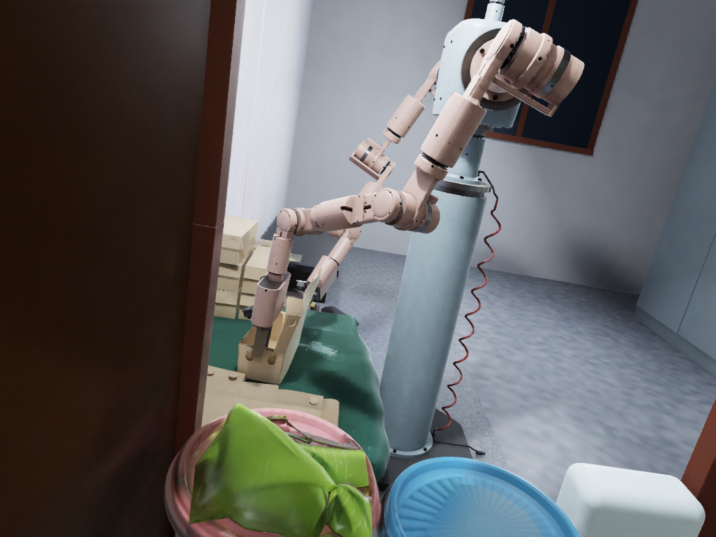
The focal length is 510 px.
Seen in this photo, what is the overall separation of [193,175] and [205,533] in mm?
440

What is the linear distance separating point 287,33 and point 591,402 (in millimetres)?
2162

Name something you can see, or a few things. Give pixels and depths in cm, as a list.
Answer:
- green plastic bag (249, 445): 71.3 cm
- wristwatch (274, 419): 80.3 cm

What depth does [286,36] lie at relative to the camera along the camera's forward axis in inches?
96.89

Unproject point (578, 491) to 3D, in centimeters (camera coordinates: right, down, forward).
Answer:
(34.2, 34.6, 79.7)

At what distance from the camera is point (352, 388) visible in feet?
4.358

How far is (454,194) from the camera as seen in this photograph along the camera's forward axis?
1293mm

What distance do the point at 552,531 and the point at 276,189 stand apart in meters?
2.573

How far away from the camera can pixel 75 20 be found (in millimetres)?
408

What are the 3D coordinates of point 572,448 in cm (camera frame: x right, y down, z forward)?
(72.8, 61.1, 174.3)

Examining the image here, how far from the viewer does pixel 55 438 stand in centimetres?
49.7

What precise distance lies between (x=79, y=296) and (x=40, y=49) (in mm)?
218

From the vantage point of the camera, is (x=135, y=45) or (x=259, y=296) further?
(x=259, y=296)

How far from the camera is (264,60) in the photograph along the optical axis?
6.623 feet

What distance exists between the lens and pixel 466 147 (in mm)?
1286

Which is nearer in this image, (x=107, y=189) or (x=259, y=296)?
(x=107, y=189)

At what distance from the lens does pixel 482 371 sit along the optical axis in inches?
86.16

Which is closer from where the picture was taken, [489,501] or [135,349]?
[135,349]
